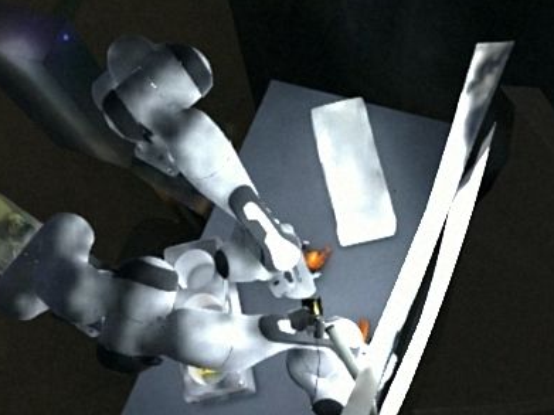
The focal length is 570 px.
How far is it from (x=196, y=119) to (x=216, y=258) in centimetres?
38.4

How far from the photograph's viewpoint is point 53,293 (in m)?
1.03

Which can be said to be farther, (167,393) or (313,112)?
(313,112)

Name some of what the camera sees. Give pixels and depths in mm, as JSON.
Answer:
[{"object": "white rectangular slab", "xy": [357, 167], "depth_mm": 1534}]

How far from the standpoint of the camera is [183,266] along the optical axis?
149.4cm

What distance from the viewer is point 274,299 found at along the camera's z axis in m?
1.50

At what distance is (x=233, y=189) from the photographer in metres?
1.14

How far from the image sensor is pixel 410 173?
5.231ft

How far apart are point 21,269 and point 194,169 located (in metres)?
0.43

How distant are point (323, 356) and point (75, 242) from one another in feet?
1.86

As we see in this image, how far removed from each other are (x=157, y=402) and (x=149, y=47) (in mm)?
857

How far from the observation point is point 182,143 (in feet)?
3.49

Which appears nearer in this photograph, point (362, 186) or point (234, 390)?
point (234, 390)

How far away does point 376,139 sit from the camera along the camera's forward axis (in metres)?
1.66

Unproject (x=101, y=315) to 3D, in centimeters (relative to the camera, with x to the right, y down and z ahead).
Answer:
(-31.2, 19.2, 102.0)

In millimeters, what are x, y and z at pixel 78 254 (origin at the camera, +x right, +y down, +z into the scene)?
(-402, 96, 1177)

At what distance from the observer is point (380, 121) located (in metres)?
1.68

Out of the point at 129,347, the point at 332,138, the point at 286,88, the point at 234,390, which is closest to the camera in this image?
the point at 129,347
